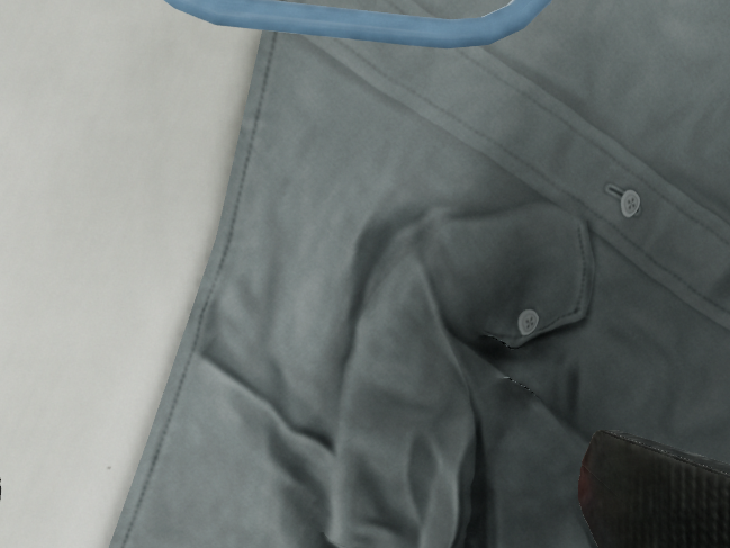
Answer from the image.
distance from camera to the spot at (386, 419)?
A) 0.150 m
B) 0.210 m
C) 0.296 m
C
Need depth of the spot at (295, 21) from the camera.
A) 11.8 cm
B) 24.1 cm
A
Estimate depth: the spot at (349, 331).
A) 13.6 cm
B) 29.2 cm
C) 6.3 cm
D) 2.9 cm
B
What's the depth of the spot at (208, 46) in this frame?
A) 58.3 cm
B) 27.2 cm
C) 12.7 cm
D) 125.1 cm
B
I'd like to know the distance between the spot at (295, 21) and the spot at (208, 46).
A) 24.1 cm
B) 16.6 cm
B
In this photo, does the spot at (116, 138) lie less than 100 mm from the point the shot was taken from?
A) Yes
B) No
B
